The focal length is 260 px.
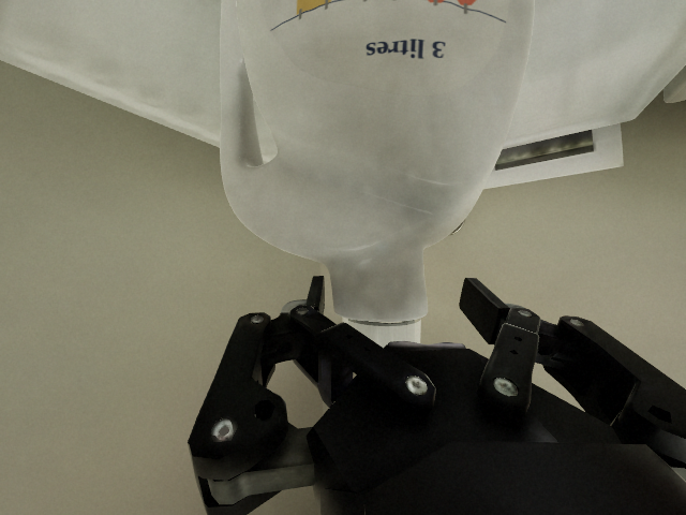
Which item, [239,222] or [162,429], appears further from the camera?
[239,222]

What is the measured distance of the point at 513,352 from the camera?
8.7cm

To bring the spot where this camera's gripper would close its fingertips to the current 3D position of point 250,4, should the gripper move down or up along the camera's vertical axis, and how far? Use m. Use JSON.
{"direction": "up", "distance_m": 0.147}

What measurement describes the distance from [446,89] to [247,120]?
0.130 metres

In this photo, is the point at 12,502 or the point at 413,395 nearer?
the point at 413,395

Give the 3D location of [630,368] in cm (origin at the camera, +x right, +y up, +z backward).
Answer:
(9.6, -3.7, -8.5)

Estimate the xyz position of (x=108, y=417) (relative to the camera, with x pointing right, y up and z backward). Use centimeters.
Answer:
(-42.5, -29.1, -46.5)

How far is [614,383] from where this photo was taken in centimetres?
8.8

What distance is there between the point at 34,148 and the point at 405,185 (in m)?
0.605

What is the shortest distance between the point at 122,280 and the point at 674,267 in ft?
3.554

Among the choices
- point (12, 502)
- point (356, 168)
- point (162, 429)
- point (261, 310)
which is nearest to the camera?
point (356, 168)

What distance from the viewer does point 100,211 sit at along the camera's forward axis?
466 millimetres

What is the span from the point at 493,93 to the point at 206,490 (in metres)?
0.167

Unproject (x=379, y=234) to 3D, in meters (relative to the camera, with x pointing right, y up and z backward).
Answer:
(0.018, 0.011, -0.124)

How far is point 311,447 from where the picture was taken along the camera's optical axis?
0.067 metres

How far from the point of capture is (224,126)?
6.72 inches

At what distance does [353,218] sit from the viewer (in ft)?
0.411

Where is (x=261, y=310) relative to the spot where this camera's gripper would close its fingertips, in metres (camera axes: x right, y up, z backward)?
(-0.274, -0.141, -0.589)

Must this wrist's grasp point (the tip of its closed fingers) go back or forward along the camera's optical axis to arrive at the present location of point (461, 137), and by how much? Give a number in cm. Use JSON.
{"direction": "back", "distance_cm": 6.6}

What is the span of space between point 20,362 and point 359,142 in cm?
59.7

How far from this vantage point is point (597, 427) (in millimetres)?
70

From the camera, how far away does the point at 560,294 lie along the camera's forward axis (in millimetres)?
609

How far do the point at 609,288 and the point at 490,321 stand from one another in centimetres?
67.0

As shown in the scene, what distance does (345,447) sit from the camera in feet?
0.205

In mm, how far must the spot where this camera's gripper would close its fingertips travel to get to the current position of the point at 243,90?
164

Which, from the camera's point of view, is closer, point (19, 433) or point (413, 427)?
point (413, 427)

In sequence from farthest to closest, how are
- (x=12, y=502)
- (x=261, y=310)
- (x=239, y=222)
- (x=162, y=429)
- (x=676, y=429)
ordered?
(x=261, y=310)
(x=239, y=222)
(x=162, y=429)
(x=12, y=502)
(x=676, y=429)
